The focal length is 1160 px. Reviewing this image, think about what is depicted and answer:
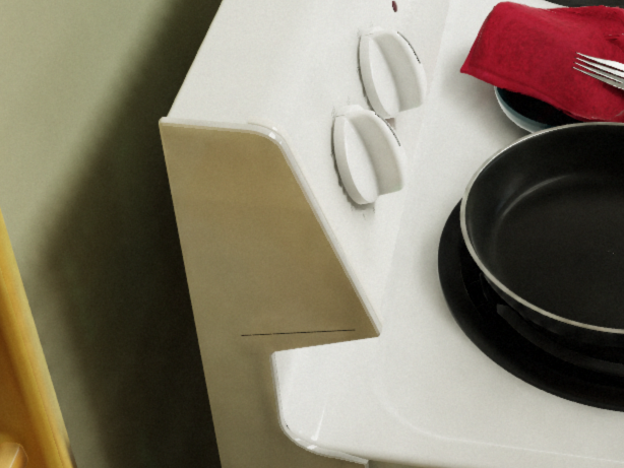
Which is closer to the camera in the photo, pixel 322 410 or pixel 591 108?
pixel 322 410

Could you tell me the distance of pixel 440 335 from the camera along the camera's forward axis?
2.471ft

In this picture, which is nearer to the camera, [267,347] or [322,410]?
[267,347]

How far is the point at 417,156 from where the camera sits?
0.877 metres

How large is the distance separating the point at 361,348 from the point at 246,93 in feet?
0.818

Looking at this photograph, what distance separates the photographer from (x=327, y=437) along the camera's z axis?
0.692m

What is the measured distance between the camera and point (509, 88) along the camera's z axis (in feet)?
2.932

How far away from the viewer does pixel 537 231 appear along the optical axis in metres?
0.803

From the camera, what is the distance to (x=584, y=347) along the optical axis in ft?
2.392

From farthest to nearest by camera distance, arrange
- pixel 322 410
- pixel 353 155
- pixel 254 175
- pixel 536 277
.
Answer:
pixel 536 277
pixel 322 410
pixel 353 155
pixel 254 175

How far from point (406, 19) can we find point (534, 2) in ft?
1.144

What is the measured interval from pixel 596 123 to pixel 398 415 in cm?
27.5

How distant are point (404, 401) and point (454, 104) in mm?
304

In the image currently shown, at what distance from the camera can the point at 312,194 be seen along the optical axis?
1.797 feet

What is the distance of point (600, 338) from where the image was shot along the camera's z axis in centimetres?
70.3

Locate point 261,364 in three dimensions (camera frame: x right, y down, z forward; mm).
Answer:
(-28, 72, 639)

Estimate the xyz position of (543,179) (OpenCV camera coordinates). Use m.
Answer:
(0.167, -0.040, 0.838)

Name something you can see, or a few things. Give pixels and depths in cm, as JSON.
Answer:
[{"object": "black pan", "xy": [595, 256], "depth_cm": 78.1}, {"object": "stove knob", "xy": [392, 88], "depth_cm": 64.5}]
